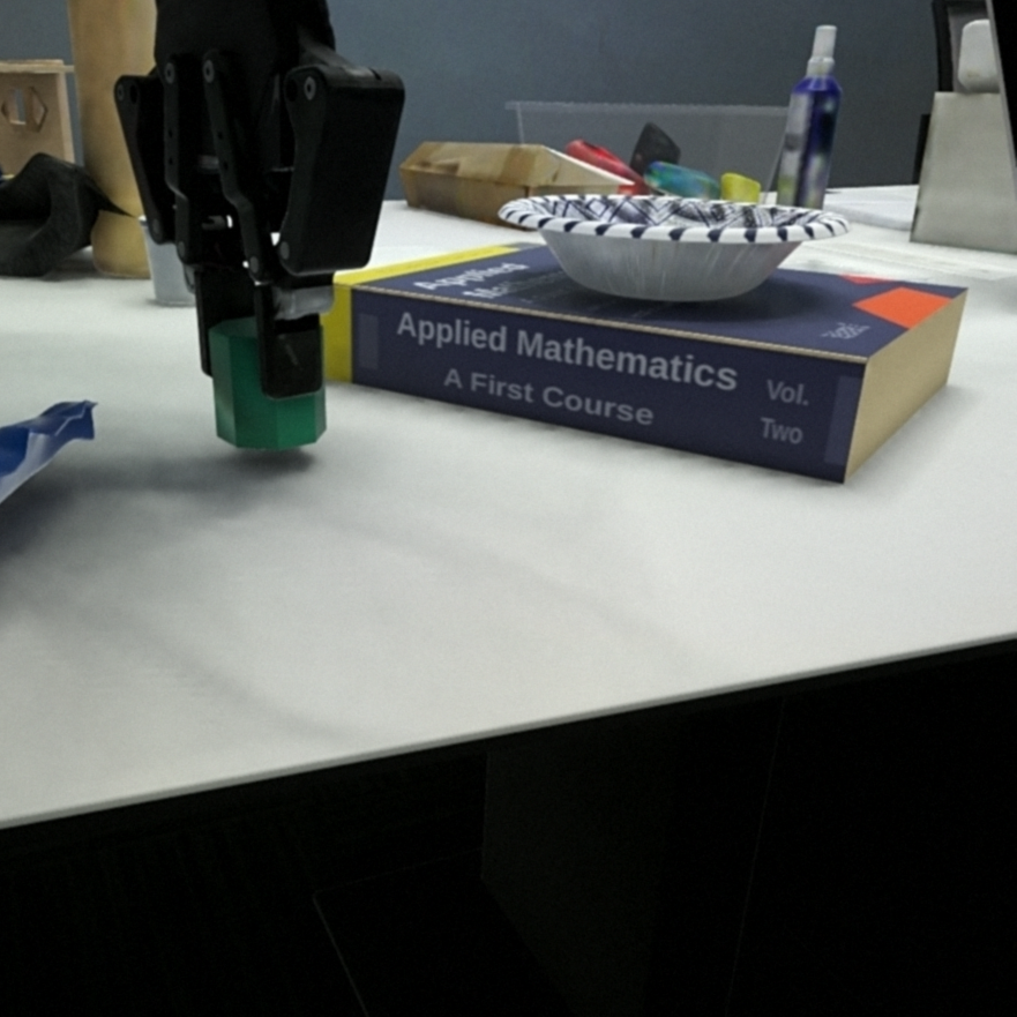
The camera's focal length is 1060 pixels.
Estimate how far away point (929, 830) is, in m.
1.430
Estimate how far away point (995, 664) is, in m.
1.856
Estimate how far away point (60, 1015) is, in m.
1.120
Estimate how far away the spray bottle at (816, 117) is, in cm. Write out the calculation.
Actual span ~ 4.7 cm
Opposite edges: (788, 113), (837, 121)
Span in pixels = sqrt((837 - 788)**2 + (121 - 113)**2) = 50 px
Depth = focal length * actual span / span in pixels = 1060 * 4.7 / 50 = 99.6 cm
